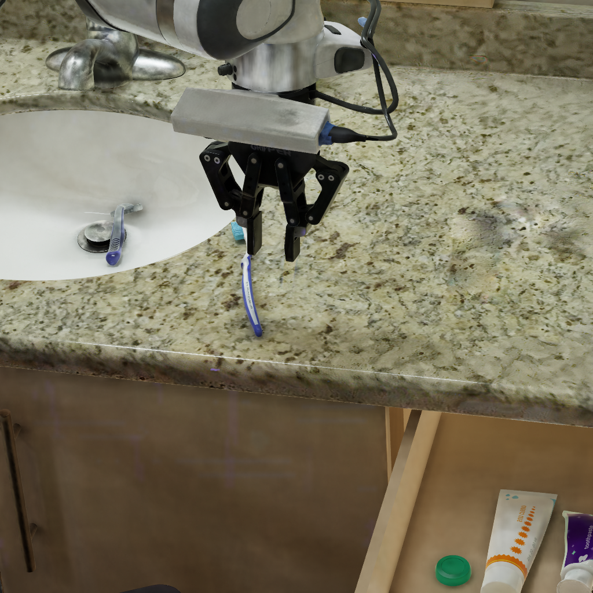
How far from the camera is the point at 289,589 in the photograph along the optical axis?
7.338 ft

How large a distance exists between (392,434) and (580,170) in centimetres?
35.3

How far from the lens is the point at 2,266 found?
243.9 centimetres

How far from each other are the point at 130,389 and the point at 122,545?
0.20m

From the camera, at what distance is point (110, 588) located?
2.30m

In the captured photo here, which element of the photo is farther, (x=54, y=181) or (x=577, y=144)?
(x=54, y=181)

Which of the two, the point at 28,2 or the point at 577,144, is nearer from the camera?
the point at 577,144

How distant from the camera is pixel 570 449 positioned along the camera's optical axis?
2142 mm

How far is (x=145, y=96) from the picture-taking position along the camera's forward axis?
244.2 centimetres

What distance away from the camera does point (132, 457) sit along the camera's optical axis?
7.156 feet

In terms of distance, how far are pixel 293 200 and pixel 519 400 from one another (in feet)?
0.89

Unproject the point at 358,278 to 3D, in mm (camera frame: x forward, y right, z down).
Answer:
(2142, 60, -17)

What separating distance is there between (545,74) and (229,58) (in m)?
0.65

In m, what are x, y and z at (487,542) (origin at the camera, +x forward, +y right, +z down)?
(2.041, 0.175, 0.225)

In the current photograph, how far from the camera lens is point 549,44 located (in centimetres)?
240.4

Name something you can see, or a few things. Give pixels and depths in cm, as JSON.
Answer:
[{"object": "razor", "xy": [116, 248], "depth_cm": 244.8}, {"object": "faucet", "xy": [110, 51], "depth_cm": 242.2}, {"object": "toothbrush", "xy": [248, 300], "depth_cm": 210.4}]

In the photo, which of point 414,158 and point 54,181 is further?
point 54,181

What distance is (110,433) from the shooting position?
2.17 metres
